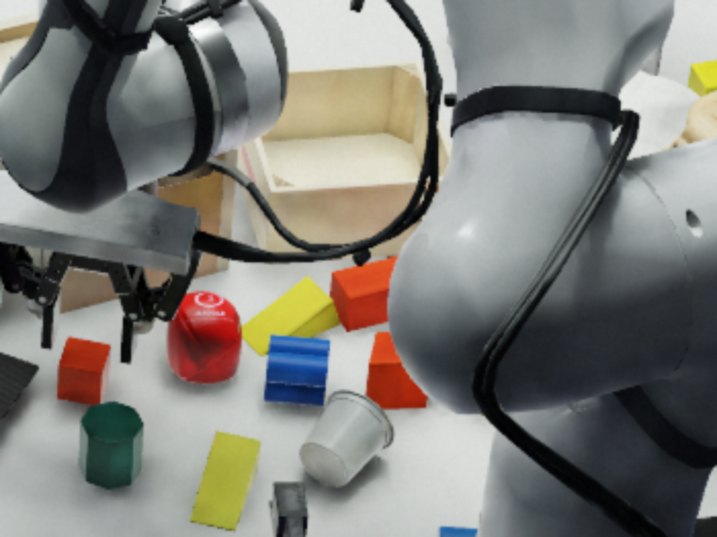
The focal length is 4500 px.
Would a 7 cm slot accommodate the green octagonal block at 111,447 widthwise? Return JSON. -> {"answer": true}
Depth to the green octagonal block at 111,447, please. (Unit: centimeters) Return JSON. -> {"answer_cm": 284}
